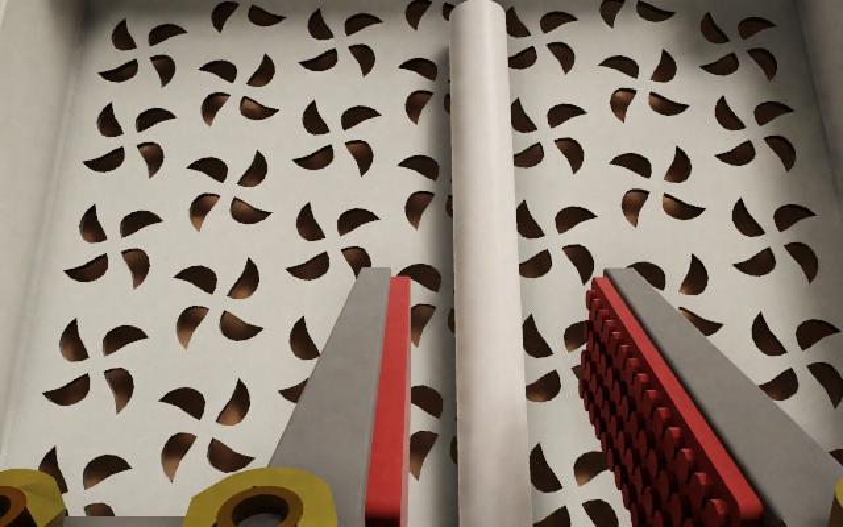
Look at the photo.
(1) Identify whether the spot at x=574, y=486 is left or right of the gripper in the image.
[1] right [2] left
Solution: [1]
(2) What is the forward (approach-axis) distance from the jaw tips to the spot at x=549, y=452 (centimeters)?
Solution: 0.9 centimeters
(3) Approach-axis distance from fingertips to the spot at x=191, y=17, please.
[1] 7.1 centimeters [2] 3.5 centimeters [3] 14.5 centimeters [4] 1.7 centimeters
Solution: [1]
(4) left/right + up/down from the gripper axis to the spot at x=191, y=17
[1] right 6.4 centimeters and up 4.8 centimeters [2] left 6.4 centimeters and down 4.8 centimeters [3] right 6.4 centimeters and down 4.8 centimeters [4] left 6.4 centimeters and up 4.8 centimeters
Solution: [4]
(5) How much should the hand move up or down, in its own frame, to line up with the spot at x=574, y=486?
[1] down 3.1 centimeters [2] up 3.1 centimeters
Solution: [1]
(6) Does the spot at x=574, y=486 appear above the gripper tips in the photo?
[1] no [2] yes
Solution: [1]
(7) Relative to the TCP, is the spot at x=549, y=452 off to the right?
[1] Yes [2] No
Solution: [1]
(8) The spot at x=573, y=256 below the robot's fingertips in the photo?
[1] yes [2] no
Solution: [2]
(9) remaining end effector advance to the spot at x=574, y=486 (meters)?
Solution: 0.005 meters
